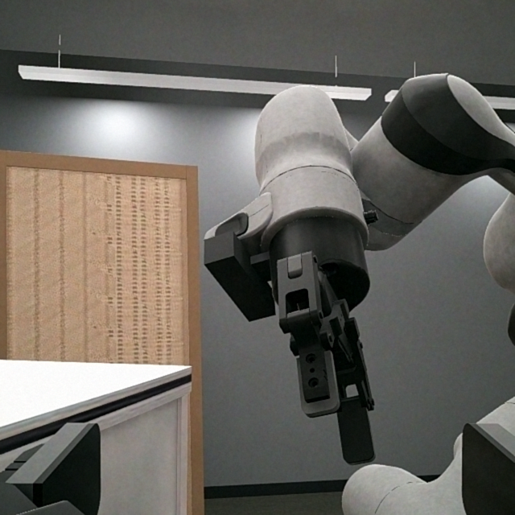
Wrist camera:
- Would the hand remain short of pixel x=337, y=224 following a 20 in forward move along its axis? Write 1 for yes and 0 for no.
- 0
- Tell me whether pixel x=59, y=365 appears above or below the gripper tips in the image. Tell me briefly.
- In the image, pixel x=59, y=365 is above the gripper tips.
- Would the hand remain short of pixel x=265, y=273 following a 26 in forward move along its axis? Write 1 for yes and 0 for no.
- 0
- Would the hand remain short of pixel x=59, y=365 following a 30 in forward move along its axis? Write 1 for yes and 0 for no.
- 0
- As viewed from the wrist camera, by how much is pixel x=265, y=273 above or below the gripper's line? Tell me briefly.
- Just 1.0 in up.
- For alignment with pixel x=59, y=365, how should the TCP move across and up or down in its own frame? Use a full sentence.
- It's 7.2 in left and 2.3 in down in the gripper's frame.
